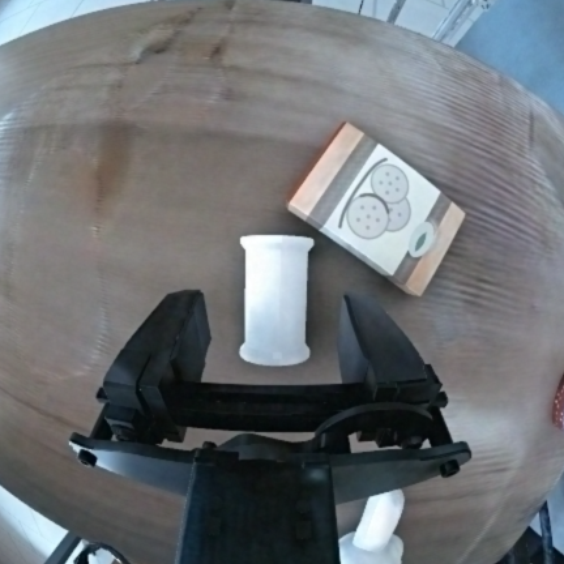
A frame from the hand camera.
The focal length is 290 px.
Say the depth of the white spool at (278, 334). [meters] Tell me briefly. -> Somewhere near 0.110 m.
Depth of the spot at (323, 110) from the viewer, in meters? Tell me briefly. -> 0.131 m, roughly.
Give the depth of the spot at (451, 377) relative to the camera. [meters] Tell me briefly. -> 0.140 m from the camera.
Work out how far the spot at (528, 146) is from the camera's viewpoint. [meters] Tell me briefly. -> About 0.131 m from the camera.
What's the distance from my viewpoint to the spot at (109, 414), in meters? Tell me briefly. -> I'd estimate 0.062 m.
